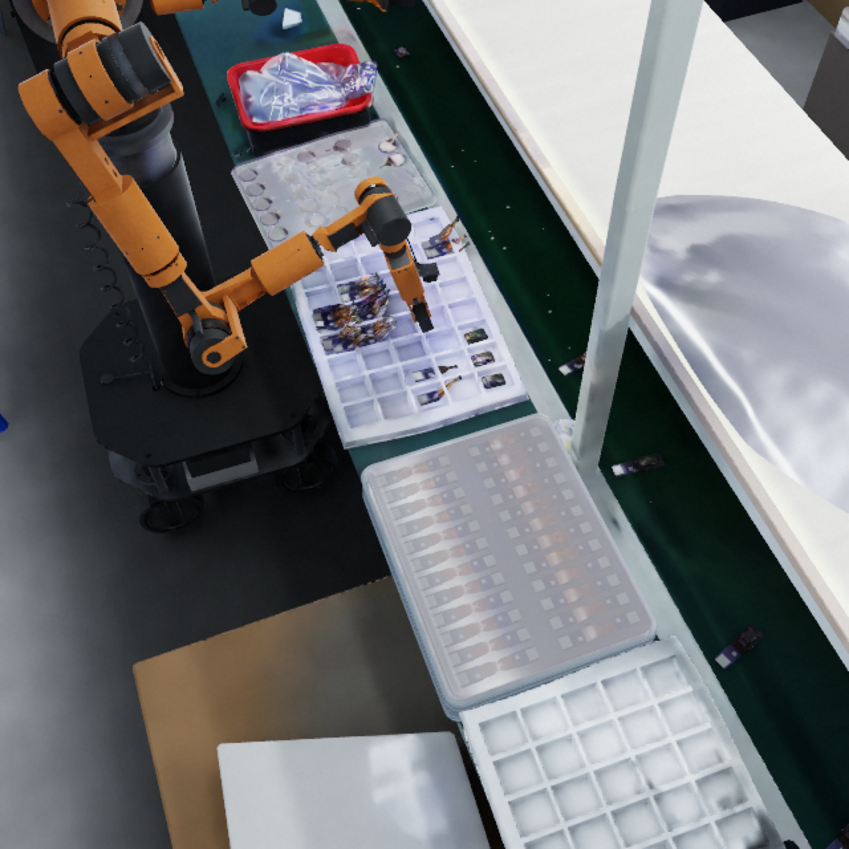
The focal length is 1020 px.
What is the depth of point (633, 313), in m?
1.329
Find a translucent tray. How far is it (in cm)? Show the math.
Location: (484, 605)
Endpoints: (406, 590), (600, 515)
Span in the image = √((600 − 406)² + (590 − 515)²) = 208 px
Physical span ≈ 31.6 cm
Depth = focal length × physical span ÷ span in the image = 1020 × 31.6 ÷ 208 = 155.0 cm
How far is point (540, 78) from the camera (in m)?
1.589
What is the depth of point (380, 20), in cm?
238.5
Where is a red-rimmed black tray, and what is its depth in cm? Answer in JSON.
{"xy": [288, 135], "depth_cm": 209.4}
